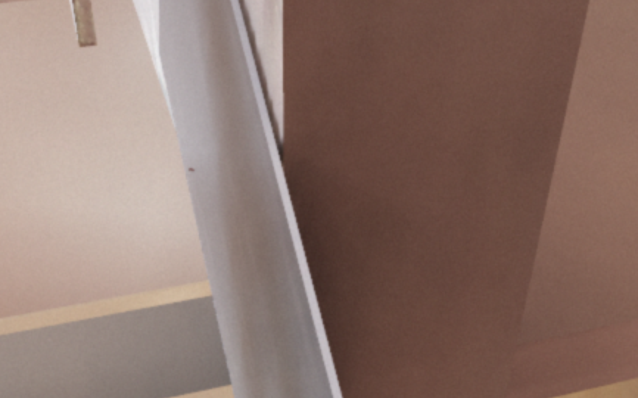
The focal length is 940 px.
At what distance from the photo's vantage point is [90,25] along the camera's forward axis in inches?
24.37

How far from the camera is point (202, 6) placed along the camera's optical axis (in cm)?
15.1

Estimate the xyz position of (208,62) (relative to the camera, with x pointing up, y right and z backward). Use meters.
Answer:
(0.022, -0.018, -0.155)

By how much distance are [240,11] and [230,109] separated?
0.020m

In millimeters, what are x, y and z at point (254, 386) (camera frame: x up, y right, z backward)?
(-33, -12, -166)

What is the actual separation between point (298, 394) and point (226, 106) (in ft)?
0.151

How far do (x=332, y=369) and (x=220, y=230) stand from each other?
0.237 feet

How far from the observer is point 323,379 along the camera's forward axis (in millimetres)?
109

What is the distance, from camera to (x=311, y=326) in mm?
111

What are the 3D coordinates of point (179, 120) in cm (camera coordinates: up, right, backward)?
(1.8, -3.2, -21.1)

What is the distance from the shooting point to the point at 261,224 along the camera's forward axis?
0.433ft

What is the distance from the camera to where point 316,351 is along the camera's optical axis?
4.36 inches

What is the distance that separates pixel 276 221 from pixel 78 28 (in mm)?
532

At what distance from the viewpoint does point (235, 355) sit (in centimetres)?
18.5

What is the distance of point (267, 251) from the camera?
13.1cm

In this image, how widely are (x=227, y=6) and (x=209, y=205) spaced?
0.061 meters

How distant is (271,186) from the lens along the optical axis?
4.73 inches
